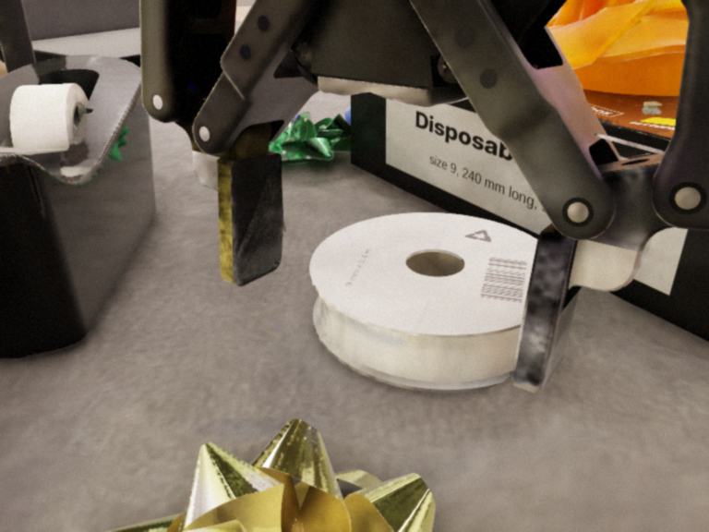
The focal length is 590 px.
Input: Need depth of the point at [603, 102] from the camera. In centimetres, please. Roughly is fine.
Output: about 23 centimeters
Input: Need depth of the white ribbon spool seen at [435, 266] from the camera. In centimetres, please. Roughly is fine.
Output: about 21 centimeters
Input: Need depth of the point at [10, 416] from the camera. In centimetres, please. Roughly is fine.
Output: about 16 centimeters
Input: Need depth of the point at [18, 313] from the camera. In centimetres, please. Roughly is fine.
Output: about 17 centimeters
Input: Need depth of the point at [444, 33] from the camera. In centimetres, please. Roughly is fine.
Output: about 11 centimeters
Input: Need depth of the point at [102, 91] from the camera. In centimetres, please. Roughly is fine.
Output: about 25 centimeters
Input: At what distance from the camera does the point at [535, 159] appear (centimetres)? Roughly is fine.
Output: about 12 centimeters
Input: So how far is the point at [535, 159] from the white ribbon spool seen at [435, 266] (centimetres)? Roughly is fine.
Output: about 10 centimeters
